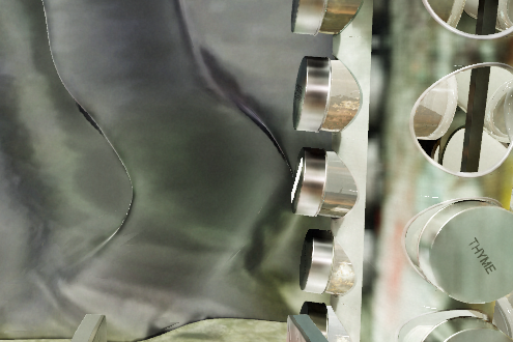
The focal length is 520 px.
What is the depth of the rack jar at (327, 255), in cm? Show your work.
Actual size: about 4.2 cm
Opposite edges: (327, 231), (327, 293)
Apparent size = 293 - 231 = 62 px
Depth = focal length * actual size / apparent size = 520 * 4.2 / 62 = 35.2 cm
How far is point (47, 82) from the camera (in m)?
0.57
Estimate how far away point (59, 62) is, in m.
0.54
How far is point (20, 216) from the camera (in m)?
0.59
